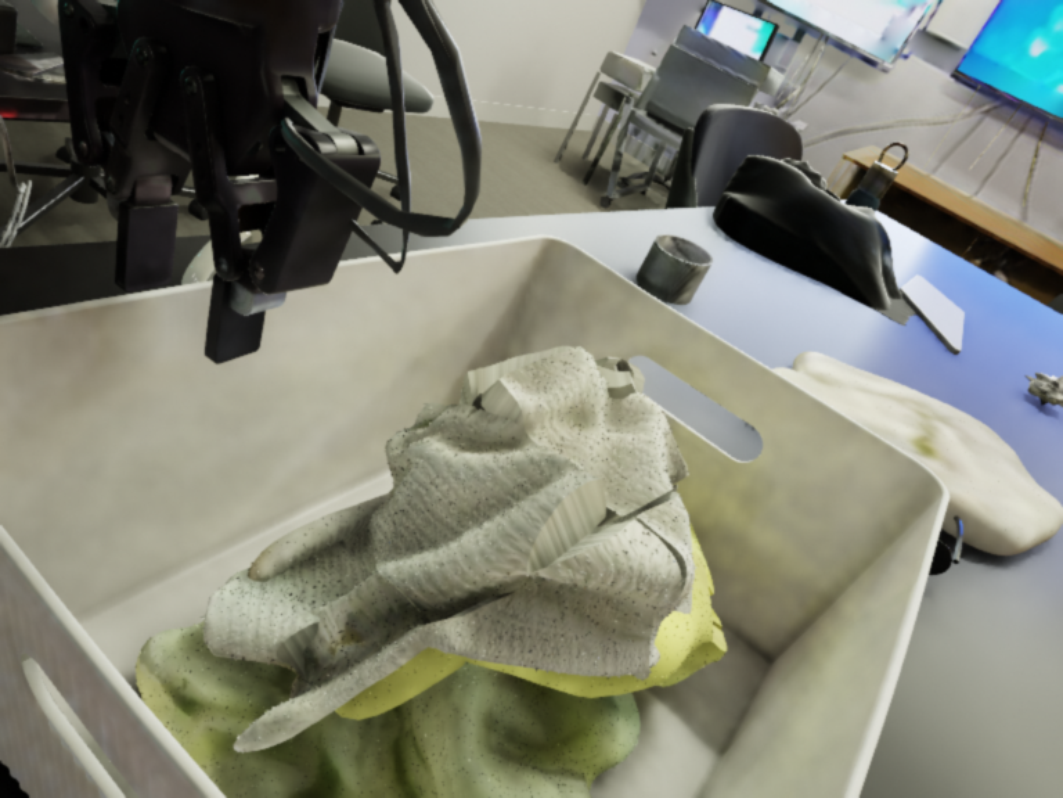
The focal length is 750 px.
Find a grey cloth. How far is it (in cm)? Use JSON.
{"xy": [515, 539], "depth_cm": 25.7}
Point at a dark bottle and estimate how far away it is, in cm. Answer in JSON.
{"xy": [861, 196], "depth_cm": 167.0}
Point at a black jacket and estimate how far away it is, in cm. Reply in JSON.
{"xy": [814, 229], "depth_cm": 128.6}
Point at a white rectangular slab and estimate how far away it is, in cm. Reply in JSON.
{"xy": [921, 298], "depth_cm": 144.3}
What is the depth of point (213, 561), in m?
0.40
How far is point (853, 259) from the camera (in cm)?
130.7
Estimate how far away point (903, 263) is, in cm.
170.2
